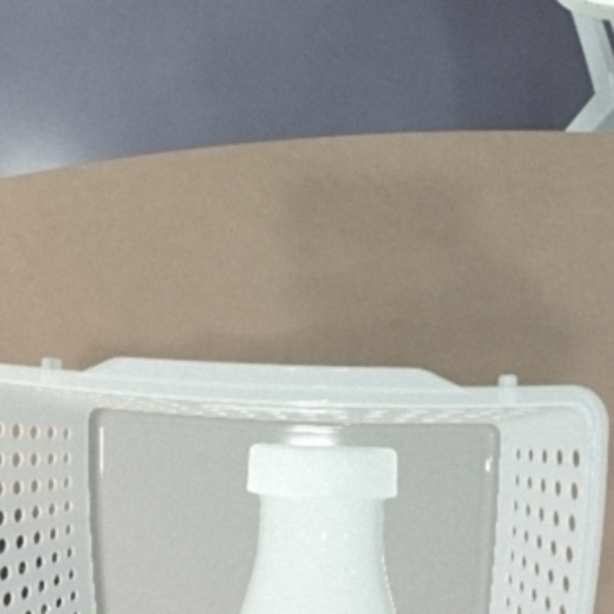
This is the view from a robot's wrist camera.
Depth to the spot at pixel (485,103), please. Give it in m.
About 1.142 m

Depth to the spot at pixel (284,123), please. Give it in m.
About 1.170 m

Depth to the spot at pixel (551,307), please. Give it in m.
About 0.222 m

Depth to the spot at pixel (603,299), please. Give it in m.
About 0.220 m

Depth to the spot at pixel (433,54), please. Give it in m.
About 1.169 m

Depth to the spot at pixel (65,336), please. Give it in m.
About 0.238 m

